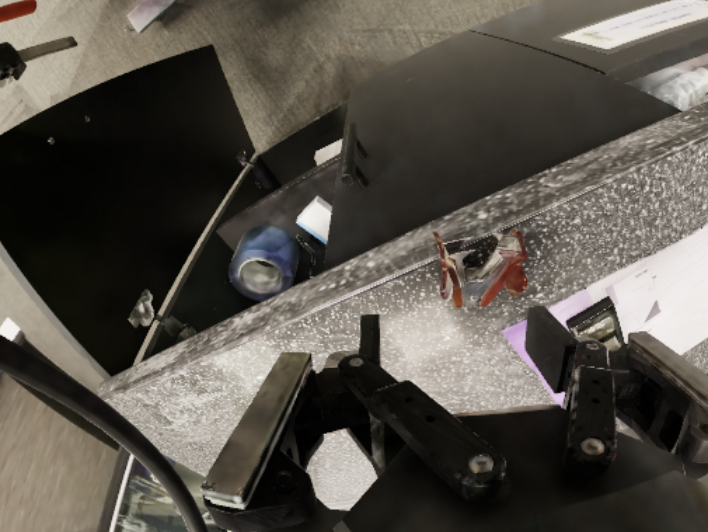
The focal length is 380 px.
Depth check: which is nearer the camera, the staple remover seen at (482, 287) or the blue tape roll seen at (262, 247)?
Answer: The staple remover.
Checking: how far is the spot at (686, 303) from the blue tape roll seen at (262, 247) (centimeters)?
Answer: 55.8 centimetres.
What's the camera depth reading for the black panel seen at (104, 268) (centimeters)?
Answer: 39.6 centimetres.
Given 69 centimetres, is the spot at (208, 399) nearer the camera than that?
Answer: Yes.
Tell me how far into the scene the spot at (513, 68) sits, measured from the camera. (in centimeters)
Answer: 40.6 centimetres.
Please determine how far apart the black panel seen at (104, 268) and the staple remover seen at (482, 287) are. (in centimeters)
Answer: 42.2 centimetres.
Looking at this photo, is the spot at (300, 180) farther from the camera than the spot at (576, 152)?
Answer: Yes.
